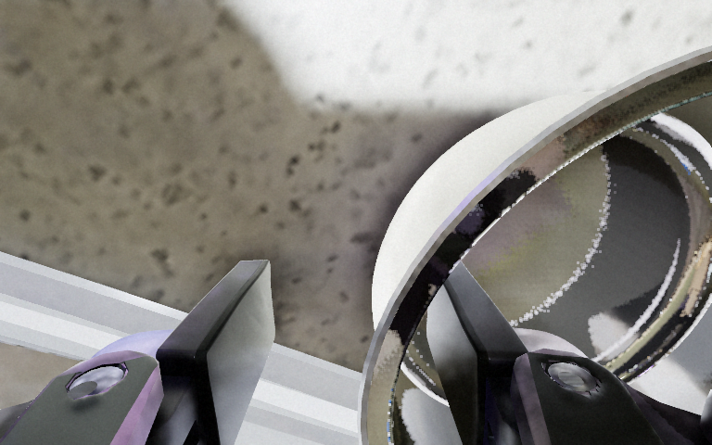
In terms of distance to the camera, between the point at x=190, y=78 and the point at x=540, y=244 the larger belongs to the point at x=540, y=244.
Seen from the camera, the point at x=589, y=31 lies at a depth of 0.078 m.
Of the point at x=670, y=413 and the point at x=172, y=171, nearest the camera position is the point at x=670, y=413.
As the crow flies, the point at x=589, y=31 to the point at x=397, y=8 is 0.044 m.
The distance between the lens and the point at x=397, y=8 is 0.073 m.
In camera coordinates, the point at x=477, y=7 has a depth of 0.074 m.
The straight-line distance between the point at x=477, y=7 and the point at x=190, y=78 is 0.063 m.
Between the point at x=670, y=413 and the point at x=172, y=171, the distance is 0.096 m.
